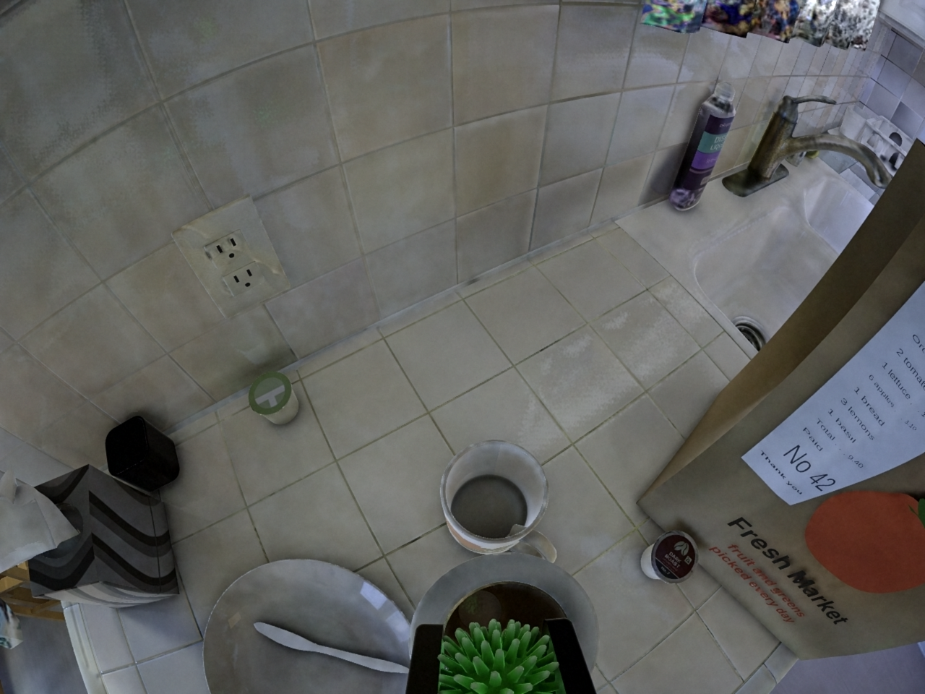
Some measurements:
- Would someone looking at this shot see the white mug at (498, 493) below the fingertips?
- No.
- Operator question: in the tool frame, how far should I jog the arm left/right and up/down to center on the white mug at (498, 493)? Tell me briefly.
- You'd move 2.8 cm to the right and 9.6 cm down.
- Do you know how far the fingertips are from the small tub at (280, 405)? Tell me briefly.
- 38.2 cm.
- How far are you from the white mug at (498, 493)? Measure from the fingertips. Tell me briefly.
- My estimate: 32.3 cm.
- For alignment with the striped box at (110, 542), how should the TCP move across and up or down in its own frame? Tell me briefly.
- Move 32.0 cm to the left and 11.6 cm down.
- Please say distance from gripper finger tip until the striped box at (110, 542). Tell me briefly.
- That's about 38.0 cm.
